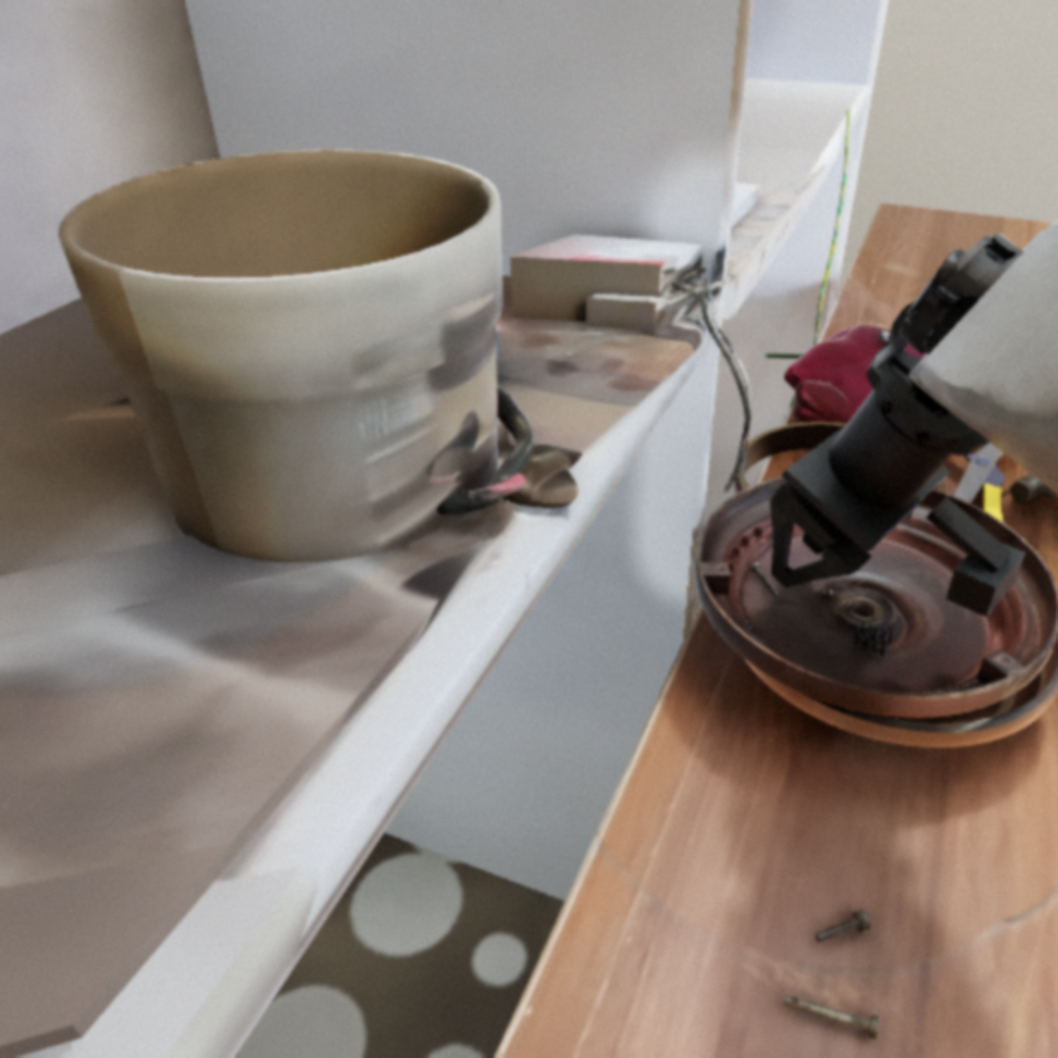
- How wide does the beige pot seen at (320, 406) measure?
- 13.7 cm
- depth check: the small carton seen at (596, 274) vs the beige pot seen at (320, 406), which is farther
- the small carton
- Between the beige pot seen at (320, 406) and the small carton seen at (596, 274), how far is it?
- 26.1 cm
